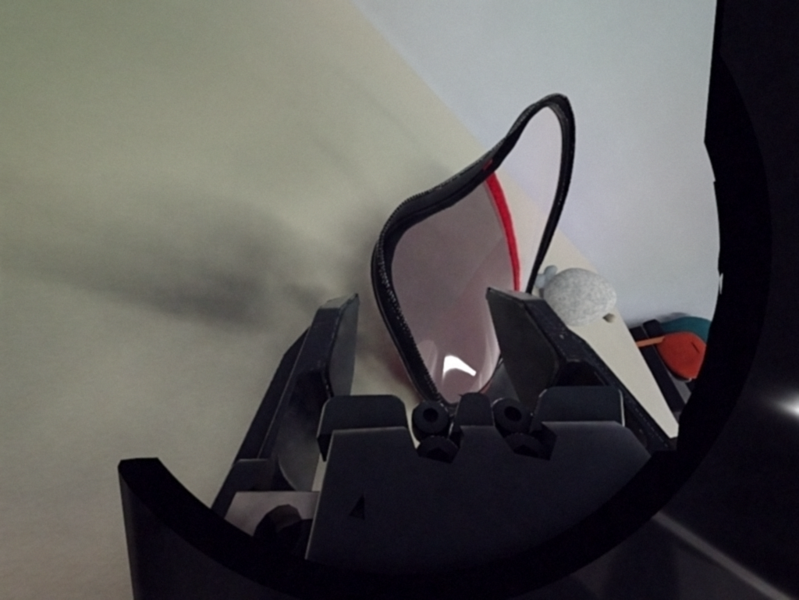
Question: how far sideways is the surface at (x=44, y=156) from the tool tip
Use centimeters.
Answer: 14 cm to the left

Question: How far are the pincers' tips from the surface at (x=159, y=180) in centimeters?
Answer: 13 cm

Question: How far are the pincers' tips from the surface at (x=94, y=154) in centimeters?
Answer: 14 cm

